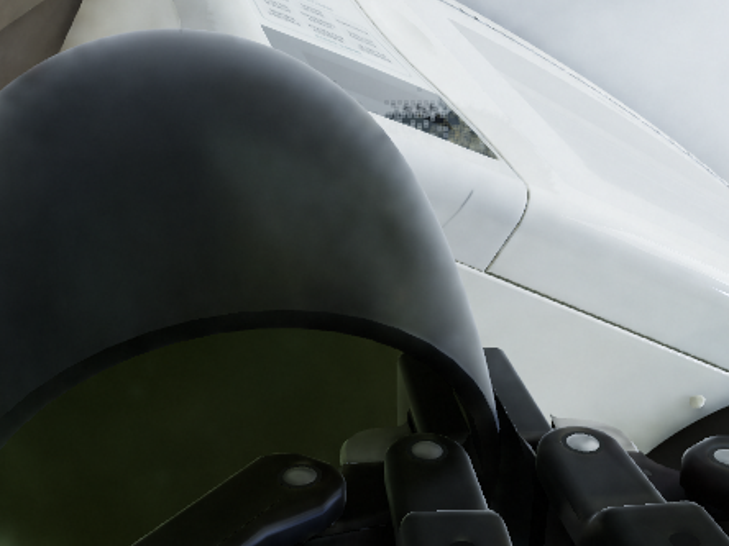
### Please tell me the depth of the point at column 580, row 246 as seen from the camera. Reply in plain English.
The point at column 580, row 246 sits 33.0 centimetres from the camera.

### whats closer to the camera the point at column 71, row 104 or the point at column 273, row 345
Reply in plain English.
The point at column 71, row 104 and the point at column 273, row 345 differ in depth, and the closer of them is the point at column 71, row 104.

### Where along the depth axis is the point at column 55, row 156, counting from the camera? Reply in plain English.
Seen from the camera, the point at column 55, row 156 lies at a depth of 13.1 centimetres.

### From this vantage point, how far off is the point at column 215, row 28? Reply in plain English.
Seen from the camera, the point at column 215, row 28 lies at a depth of 32.0 centimetres.

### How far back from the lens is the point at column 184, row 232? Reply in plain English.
The distance from the camera to the point at column 184, row 232 comes out to 11.8 centimetres.

